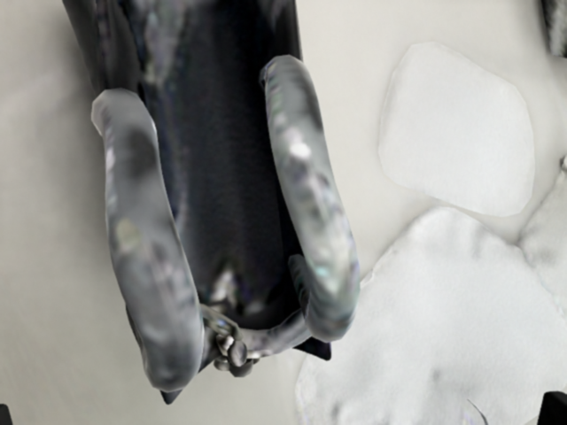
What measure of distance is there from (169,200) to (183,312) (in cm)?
11.1

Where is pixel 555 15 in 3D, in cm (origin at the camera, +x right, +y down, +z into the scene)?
(18.7, -13.6, 39.0)

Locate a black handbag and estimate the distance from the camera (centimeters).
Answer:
(283, 269), 27.5 centimeters

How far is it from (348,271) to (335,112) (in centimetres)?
24.7

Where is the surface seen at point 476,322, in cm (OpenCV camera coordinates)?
(15.6, 8.9, 46.0)

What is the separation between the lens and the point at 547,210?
1.471ft

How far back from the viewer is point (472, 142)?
0.42 m

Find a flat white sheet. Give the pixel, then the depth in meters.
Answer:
(456, 135), 0.413 meters

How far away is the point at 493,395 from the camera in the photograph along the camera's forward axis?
479mm

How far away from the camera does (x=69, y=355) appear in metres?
0.39

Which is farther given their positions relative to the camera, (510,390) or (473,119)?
(510,390)

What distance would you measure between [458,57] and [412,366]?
237 mm

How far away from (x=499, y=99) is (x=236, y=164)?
24.5 cm

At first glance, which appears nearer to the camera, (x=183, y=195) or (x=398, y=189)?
(x=183, y=195)

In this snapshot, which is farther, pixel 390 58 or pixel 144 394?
pixel 144 394

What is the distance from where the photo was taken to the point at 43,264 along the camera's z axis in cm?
37.2

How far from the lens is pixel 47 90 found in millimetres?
343

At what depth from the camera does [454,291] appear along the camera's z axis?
1.467ft

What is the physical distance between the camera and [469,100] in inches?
16.04
